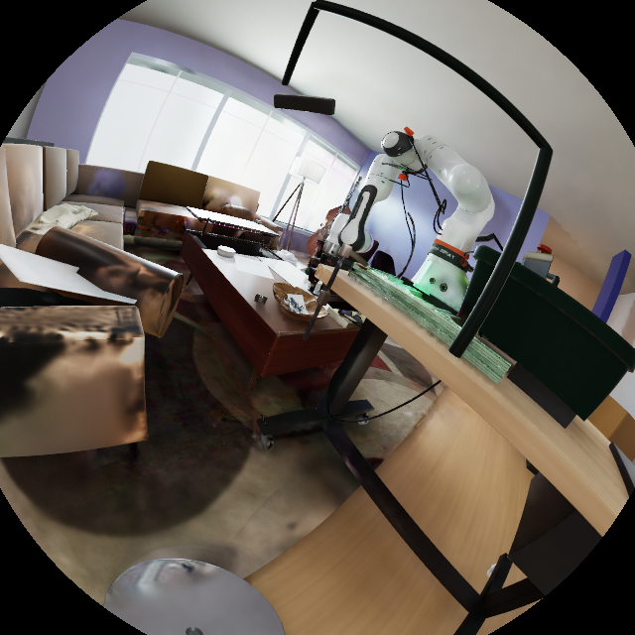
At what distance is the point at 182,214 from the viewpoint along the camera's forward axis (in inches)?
69.00

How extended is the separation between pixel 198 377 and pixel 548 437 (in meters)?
1.183

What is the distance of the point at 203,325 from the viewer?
53.96 inches

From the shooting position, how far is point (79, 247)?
1.309ft

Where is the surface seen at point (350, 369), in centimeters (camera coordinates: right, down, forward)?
(11.7, 18.3, 85.3)

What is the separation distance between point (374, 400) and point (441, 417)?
60.6cm

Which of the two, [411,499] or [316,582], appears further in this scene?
[411,499]

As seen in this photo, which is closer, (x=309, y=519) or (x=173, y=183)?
(x=309, y=519)

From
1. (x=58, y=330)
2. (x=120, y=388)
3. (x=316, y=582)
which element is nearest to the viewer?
(x=58, y=330)

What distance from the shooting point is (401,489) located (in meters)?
0.878

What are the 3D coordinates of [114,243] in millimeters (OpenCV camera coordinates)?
(-997, -363, 895)

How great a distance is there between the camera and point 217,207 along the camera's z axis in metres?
2.326

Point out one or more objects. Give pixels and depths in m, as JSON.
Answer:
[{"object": "brown wooden bowl", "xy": [283, 288], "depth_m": 1.158}, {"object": "white paper sheet", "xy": [265, 272], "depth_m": 1.384}]

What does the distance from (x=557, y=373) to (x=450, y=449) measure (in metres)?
1.251

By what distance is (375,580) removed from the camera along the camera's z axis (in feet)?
1.521

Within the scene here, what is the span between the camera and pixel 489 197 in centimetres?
52.1

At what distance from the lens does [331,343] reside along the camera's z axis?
108.0cm

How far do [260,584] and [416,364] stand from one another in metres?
2.105
